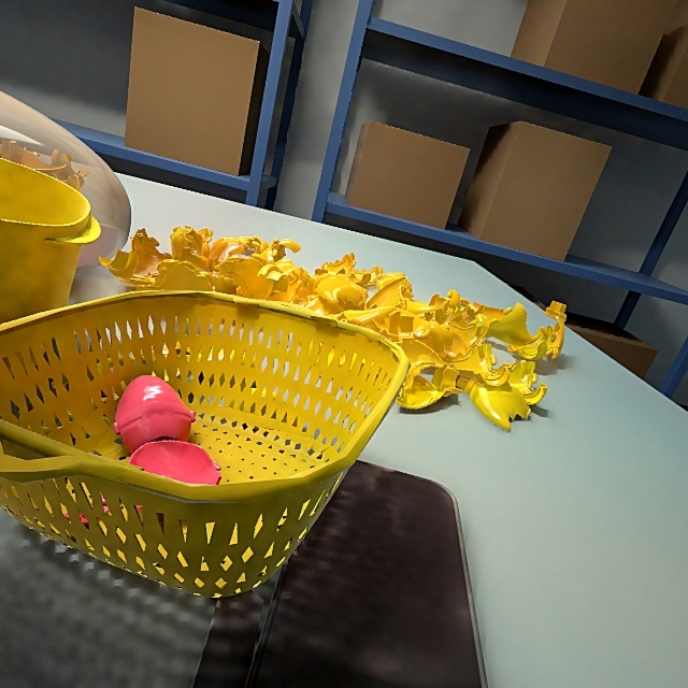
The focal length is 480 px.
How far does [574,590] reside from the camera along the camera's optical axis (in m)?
0.24

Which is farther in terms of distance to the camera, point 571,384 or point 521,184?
point 521,184

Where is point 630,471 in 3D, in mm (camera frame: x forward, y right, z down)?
(373, 224, 100)

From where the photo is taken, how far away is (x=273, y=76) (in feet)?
5.10

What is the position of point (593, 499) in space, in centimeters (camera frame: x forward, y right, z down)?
(32.3, 16.9, 10.5)

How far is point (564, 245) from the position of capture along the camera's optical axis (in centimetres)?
180.6

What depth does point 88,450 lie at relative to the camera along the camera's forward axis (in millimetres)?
236

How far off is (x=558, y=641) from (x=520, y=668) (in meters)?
0.03

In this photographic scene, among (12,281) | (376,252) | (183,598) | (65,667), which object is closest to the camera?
(65,667)

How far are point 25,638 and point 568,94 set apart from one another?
78.42 inches

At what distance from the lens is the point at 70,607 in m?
0.17

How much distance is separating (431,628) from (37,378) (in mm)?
201

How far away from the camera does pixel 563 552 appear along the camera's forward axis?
0.27 metres

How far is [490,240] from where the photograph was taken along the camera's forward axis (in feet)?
5.91

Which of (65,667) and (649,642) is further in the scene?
(649,642)

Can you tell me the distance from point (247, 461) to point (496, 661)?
0.14 m

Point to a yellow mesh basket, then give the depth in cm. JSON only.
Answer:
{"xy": [54, 455], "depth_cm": 13.0}

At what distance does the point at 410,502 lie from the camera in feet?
0.83

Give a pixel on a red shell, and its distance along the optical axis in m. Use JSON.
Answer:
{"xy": [147, 411], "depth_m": 0.245}
